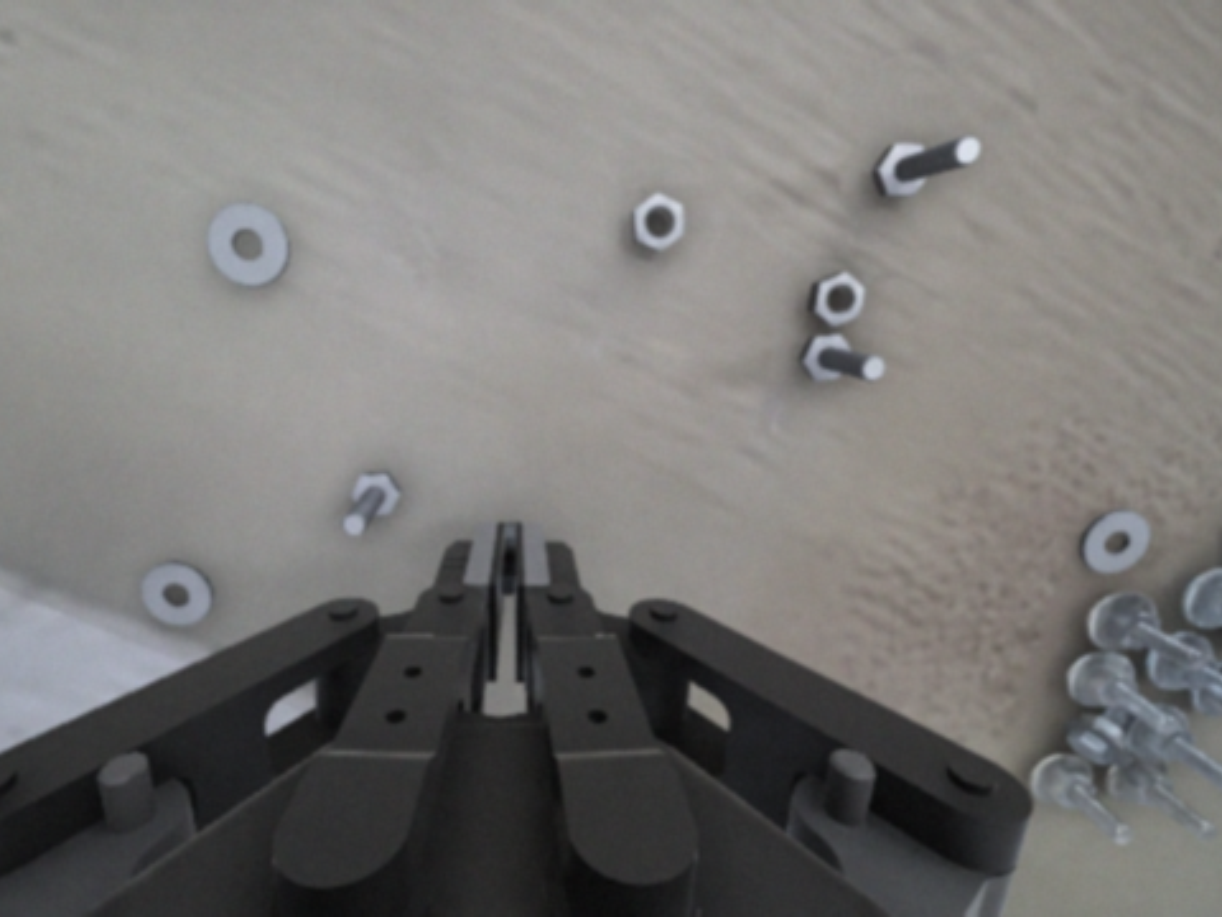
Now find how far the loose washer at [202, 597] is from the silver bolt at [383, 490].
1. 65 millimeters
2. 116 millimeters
1. 65 millimeters
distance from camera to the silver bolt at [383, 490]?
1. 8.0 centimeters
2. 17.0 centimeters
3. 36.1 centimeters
2. 17.0 centimeters
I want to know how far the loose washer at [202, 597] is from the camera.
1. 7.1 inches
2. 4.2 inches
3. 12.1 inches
1. 7.1 inches
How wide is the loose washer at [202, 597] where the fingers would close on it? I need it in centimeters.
2.0 centimeters
